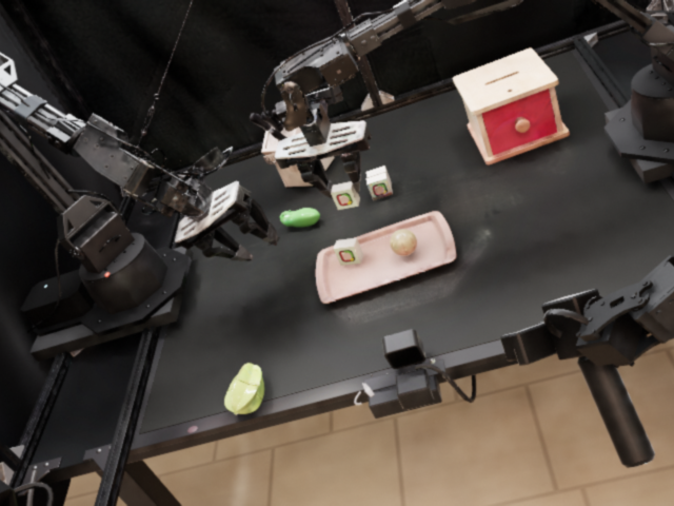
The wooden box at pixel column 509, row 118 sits 1.2 m from the camera.
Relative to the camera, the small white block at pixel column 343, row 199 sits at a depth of 1.2 m.
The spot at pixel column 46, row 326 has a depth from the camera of 1.3 m.
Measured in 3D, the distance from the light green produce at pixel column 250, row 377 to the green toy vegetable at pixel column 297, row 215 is 0.4 m.
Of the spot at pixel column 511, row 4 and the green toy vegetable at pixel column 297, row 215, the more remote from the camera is the green toy vegetable at pixel column 297, row 215.
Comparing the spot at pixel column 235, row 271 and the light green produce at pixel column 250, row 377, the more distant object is the spot at pixel column 235, row 271.
